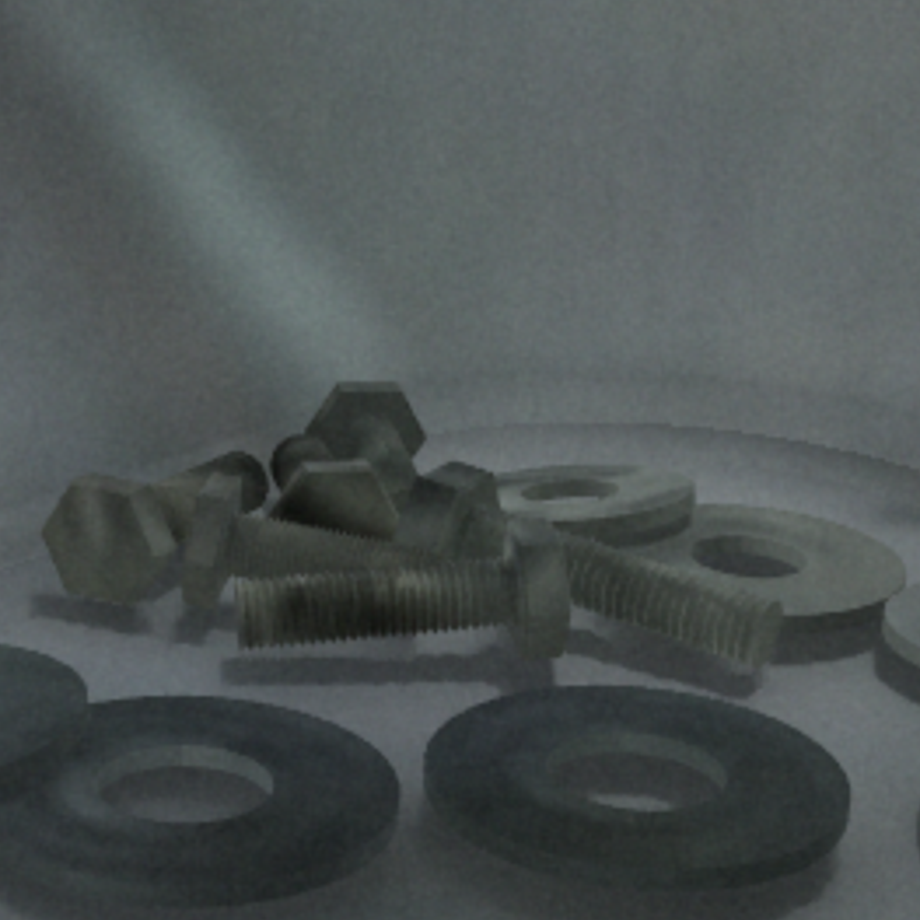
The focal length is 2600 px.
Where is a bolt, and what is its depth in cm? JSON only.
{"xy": [596, 564], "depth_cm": 20.7}
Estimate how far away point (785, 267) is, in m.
0.26
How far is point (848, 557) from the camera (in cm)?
22.0
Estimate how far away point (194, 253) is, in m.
0.23
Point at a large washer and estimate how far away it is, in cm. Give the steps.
Location: (494, 746)
Edges: (424, 788), (850, 788)
Apparent size = 850 - 424 = 426 px
Real size ≈ 2.9 cm
Depth = focal length × real size / apparent size = 2600 × 2.9 / 426 = 17.7 cm
